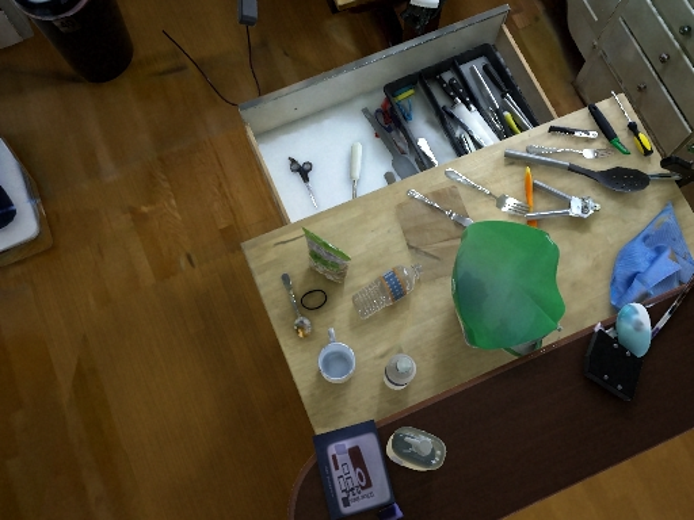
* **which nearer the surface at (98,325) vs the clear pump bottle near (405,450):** The clear pump bottle near (405,450)
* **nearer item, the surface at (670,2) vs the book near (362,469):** The book near (362,469)
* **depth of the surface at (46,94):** 2.9 m
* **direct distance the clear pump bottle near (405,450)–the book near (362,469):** 0.2 m
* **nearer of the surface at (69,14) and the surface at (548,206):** The surface at (548,206)
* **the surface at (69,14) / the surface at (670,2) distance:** 1.9 m
